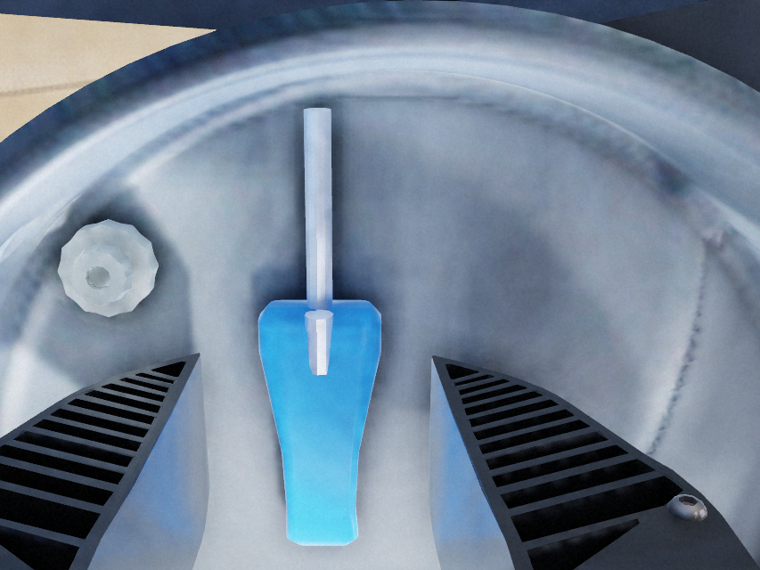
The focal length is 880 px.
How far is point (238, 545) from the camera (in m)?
0.155
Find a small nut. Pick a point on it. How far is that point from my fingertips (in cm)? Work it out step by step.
Where the fingertips would meet: pixel (318, 432), depth ≈ 13.5 cm
Small nut: pixel (95, 284), depth ≈ 13.4 cm
Ahead = object depth - fingertip depth = 13.4 - 13.5 = -0.1 cm
Right of the fingertips ≈ -3.4 cm
Down from the fingertips ≈ -2.3 cm
Distance = √(ahead² + right² + down²) = √((-0.1)² + (-3.4)² + (-2.3)²) = 4.1 cm
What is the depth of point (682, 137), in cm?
10.9
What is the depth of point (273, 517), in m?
0.154
